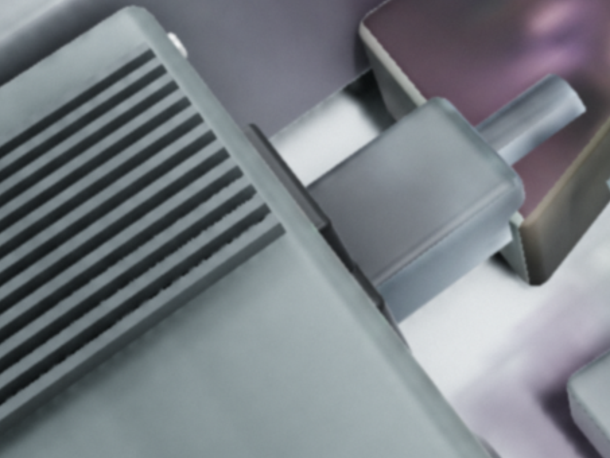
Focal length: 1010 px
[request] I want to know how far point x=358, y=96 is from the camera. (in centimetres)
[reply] 19.5
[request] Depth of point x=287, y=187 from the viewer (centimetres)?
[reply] 12.7
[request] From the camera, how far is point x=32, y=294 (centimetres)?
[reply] 11.6
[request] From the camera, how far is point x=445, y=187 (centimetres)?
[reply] 14.5
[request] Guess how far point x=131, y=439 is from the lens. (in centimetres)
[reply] 10.8
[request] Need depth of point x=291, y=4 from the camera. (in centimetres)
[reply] 16.1
